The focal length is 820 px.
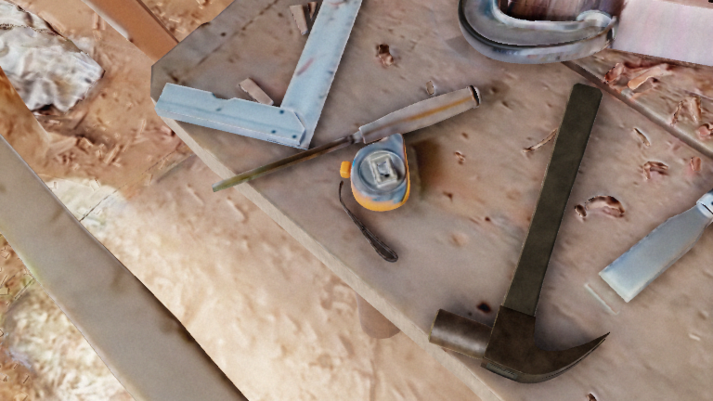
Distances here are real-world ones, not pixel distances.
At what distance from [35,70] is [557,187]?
4.323 ft

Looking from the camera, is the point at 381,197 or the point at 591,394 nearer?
the point at 591,394

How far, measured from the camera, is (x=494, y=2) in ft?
2.642

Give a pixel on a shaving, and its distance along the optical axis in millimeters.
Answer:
(635,81), 782 millimeters

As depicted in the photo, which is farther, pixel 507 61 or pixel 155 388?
pixel 507 61

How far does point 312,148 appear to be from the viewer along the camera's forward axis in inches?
30.10

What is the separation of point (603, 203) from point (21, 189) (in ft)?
1.604

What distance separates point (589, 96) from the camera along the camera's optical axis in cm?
75.6

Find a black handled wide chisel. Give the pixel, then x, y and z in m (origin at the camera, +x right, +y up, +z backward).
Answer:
(679, 229), at (0.276, -0.025, -0.703)

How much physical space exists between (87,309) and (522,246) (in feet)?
1.154

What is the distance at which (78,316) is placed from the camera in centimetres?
59.9

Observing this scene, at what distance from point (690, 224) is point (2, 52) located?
4.798ft

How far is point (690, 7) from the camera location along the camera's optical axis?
731 mm

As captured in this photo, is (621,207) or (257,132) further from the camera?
(257,132)

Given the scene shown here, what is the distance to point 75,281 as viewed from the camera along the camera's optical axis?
613 mm

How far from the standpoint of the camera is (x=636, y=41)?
0.787m

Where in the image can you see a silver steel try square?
(283, 120)

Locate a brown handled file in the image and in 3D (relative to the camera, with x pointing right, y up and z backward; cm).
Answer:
[408, 119], at (4.8, 7.5, -76.1)

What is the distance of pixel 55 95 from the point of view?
1677 millimetres

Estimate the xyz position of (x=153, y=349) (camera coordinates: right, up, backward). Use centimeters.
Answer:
(-14.4, -10.6, -58.5)

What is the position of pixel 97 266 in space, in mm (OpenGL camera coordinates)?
(-194, -50, -617)

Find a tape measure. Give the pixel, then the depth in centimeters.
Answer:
(378, 187), 71.3 centimeters
